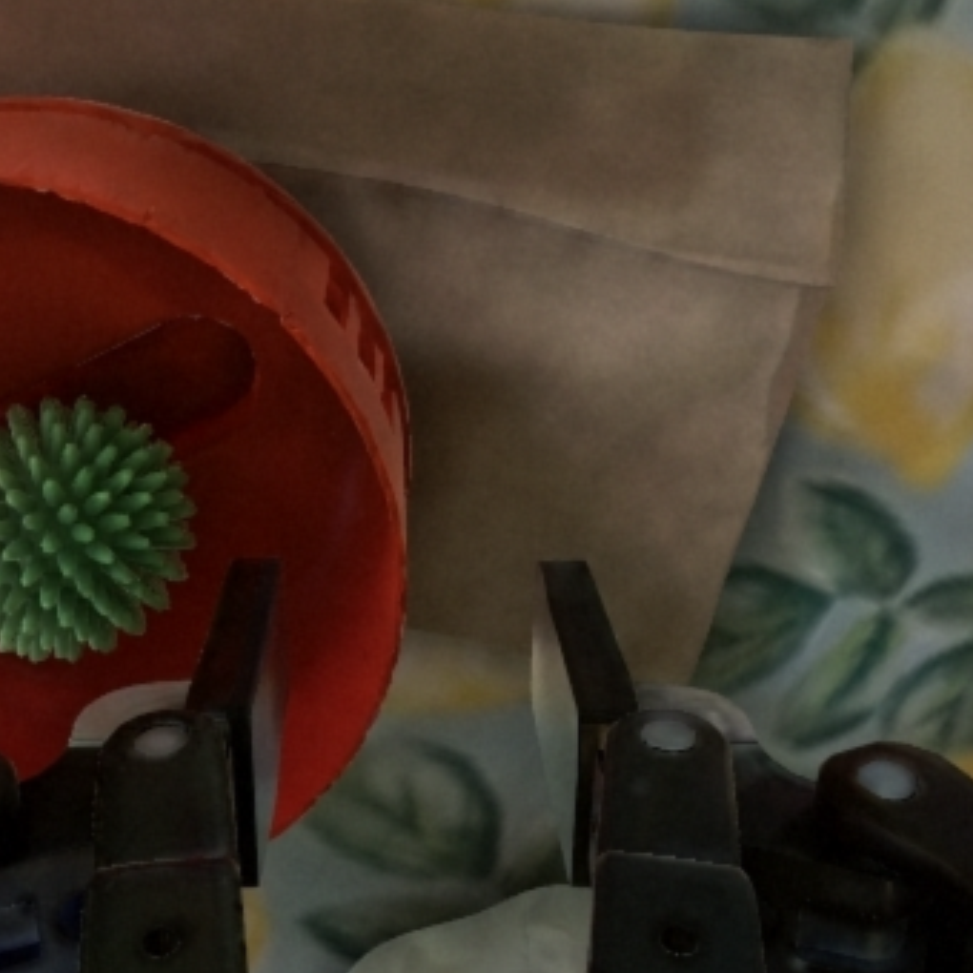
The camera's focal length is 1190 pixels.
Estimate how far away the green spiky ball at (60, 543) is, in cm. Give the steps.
Real size ≈ 4.3 cm
Edges: (60, 407), (60, 660)
Size in pixels = 660 - 407 = 253 px
Distance = focal length · real size / size in pixels = 1190 · 4.3 / 253 = 20.2 cm
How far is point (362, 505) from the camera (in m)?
0.219
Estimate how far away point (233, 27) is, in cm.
20.7
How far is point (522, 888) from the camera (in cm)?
27.6
